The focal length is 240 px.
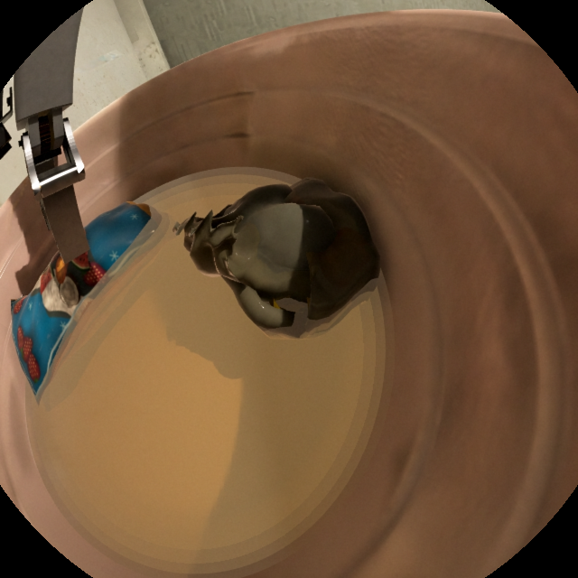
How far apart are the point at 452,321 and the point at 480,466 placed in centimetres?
3.9

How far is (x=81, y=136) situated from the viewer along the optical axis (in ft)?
0.490

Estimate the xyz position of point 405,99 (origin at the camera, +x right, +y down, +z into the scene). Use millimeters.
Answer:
(44, -72, 64)

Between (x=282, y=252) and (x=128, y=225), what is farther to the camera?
(x=128, y=225)

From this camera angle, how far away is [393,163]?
85mm

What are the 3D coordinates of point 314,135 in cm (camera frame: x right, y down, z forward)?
(1.6, -9.7, 13.1)

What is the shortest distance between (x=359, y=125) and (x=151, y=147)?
0.211 meters

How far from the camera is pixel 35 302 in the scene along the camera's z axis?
0.123 meters

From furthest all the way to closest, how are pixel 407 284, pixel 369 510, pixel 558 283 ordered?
pixel 407 284 > pixel 369 510 > pixel 558 283

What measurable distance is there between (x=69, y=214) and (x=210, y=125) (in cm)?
14.0

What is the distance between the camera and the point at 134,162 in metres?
0.195

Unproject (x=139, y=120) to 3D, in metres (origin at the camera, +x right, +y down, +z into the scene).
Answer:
(-0.151, -0.170, 0.167)

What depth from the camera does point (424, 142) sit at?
61mm

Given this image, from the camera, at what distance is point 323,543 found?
0.154 ft

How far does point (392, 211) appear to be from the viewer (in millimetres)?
91

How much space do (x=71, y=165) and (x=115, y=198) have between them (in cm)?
15.0

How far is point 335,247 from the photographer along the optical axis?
0.343ft

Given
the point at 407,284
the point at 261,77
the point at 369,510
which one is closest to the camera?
the point at 369,510

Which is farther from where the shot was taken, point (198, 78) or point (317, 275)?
point (198, 78)

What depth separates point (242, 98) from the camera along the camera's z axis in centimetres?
14.5

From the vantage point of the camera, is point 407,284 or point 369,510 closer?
point 369,510

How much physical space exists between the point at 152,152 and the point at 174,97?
64 mm

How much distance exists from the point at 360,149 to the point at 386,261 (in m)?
0.058
